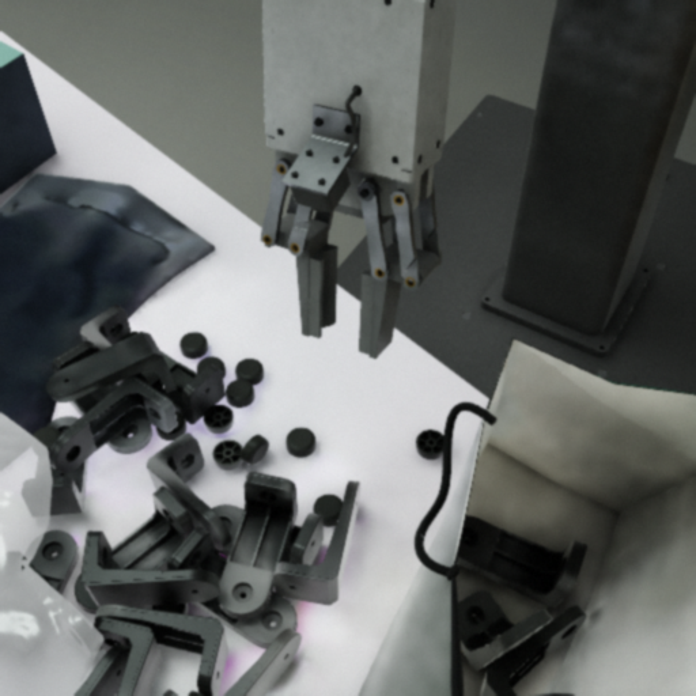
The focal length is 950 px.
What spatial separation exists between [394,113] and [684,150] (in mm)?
1838

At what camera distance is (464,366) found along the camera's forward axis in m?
1.187

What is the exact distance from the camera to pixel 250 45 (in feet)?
7.858

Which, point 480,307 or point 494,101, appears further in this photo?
point 494,101

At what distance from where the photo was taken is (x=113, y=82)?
7.514ft

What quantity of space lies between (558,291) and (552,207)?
12.8 centimetres

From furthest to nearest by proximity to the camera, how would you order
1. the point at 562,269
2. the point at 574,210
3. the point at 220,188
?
the point at 220,188 → the point at 562,269 → the point at 574,210

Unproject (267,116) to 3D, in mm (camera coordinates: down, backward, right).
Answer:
(-125, -515, -44)

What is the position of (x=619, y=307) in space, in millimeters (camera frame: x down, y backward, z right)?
(-52, -1237, 352)

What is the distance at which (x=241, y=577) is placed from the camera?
629 mm

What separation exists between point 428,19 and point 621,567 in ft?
1.218

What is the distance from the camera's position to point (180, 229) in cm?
86.4

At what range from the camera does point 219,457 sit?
0.709 metres

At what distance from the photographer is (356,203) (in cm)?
52.5

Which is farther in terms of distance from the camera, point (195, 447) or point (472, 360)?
point (472, 360)

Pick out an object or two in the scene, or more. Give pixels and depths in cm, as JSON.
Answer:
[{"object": "dark grey plastic bracket", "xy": [483, 630], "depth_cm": 61.0}, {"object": "black round cap", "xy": [295, 441], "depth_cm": 71.1}]

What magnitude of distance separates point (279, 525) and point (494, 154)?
3.086ft

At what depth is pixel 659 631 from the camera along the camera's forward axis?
525 millimetres
